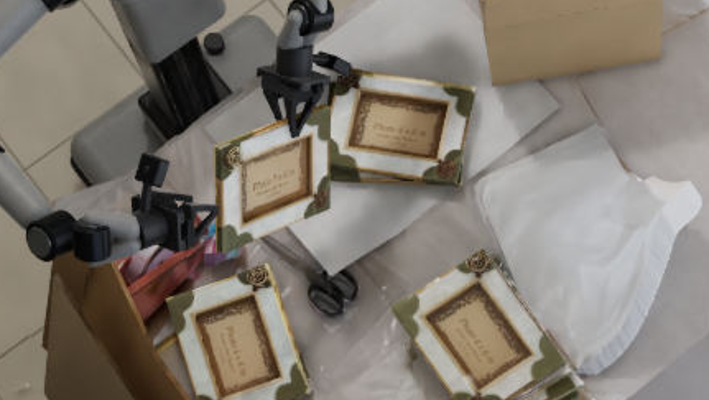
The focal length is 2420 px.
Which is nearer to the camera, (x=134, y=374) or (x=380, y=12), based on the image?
(x=134, y=374)

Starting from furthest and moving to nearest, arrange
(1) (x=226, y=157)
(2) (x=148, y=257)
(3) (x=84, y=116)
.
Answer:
(3) (x=84, y=116)
(2) (x=148, y=257)
(1) (x=226, y=157)

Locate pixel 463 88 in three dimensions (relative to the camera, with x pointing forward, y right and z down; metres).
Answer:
(4.049, 0.182, -0.187)

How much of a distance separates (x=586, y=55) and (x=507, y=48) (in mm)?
149

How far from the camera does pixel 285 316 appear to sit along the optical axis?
394.3 cm

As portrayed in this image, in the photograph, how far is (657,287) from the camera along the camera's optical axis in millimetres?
3801

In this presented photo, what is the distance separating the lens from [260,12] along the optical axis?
5073 mm

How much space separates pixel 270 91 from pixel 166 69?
729 millimetres

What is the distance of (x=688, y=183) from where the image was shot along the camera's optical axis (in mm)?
3848

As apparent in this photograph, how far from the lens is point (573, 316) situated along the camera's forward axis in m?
3.881

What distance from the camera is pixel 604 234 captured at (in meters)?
3.914

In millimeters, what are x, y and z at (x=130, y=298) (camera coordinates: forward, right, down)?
(3718, -344, 152)

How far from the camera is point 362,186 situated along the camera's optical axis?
4.042m

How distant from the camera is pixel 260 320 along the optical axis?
3945mm

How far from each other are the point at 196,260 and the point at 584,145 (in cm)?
67.2

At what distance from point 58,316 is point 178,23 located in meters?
0.562

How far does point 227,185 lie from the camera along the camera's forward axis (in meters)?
3.676

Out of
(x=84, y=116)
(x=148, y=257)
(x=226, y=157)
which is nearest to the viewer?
(x=226, y=157)

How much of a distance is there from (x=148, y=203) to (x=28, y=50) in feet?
5.291

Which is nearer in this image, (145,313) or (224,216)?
(224,216)

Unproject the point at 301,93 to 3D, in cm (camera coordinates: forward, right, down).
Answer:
(369.9, -8.0, -16.3)

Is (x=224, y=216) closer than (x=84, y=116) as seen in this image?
Yes

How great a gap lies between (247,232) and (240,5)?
142.0cm
